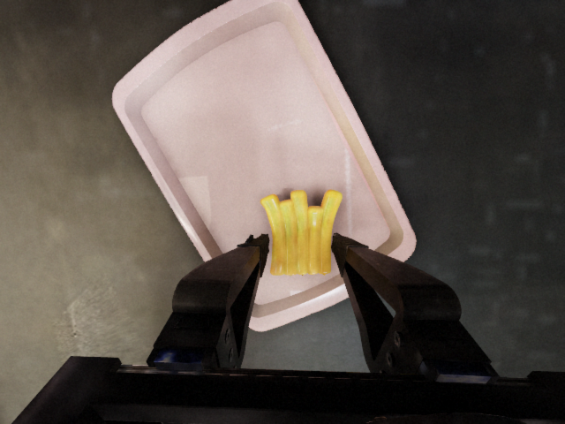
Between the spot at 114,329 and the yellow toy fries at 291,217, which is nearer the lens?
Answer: The yellow toy fries at 291,217
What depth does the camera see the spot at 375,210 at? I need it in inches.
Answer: Approx. 6.3in
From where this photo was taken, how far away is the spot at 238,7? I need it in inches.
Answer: Approx. 5.4in
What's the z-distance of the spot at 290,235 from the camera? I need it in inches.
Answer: Approx. 5.5in
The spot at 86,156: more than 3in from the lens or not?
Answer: Yes
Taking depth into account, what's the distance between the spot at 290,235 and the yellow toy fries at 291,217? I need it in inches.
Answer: Approx. 0.5in
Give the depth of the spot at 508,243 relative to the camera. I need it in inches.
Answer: Approx. 6.4in
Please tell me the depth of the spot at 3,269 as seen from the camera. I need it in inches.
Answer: Approx. 6.9in
